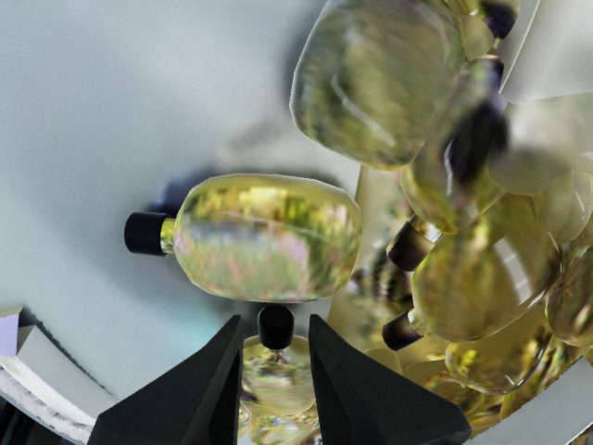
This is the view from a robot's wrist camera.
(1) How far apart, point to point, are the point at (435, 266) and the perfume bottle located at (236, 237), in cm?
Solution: It's about 7 centimeters.
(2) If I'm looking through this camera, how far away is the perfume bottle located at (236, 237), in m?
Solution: It's roughly 0.08 meters from the lens.
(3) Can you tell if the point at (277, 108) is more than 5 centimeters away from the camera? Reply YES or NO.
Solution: YES
